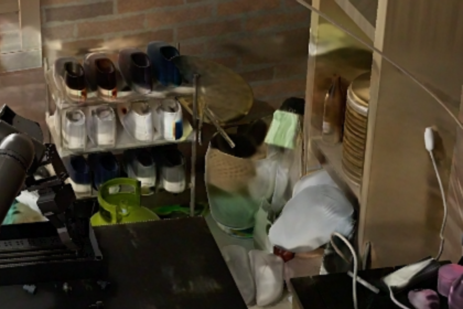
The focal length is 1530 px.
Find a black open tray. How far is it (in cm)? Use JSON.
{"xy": [72, 268], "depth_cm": 355.4}
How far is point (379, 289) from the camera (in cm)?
402.0
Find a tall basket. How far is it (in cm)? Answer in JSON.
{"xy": [229, 168], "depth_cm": 482.1}
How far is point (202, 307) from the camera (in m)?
3.484
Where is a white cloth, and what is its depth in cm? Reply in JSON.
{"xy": [322, 214], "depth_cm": 458.8}
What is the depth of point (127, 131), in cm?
485.7
